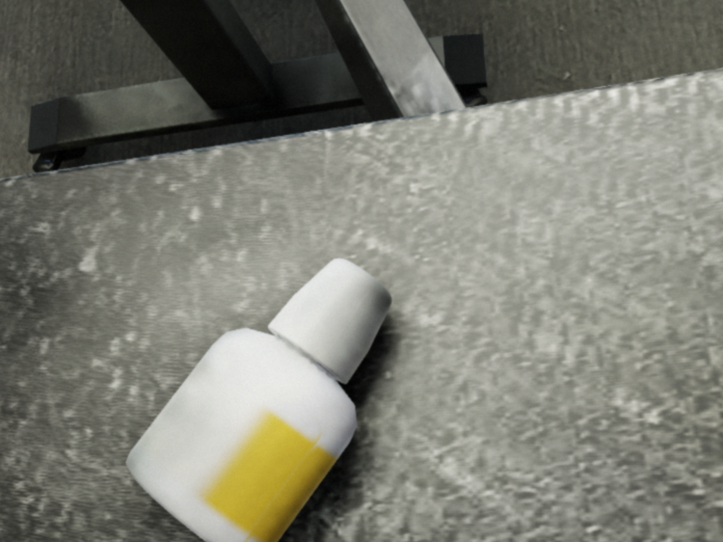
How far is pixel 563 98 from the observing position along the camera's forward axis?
0.240 m

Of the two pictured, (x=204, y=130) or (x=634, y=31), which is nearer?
(x=634, y=31)

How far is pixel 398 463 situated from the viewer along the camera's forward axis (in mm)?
220

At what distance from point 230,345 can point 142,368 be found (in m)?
0.038

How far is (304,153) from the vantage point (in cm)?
25.2

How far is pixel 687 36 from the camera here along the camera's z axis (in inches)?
46.26

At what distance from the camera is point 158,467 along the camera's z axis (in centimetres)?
20.7

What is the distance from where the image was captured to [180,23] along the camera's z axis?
1002 millimetres

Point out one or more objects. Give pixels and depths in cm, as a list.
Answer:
- white bottle [230,487]: 20.1 cm

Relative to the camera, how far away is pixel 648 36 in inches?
46.73

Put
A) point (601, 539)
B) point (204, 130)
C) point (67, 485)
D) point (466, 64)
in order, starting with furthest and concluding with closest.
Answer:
point (204, 130)
point (466, 64)
point (67, 485)
point (601, 539)

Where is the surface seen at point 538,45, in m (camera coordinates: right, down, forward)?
(0.229, -0.292, 1.219)

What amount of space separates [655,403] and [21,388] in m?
0.160

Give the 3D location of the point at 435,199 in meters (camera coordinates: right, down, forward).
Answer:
(0.019, -0.018, 0.239)

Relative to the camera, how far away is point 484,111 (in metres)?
0.244

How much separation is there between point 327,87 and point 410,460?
97.8 cm

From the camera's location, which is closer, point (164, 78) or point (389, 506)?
point (389, 506)

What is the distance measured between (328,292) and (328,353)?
14mm
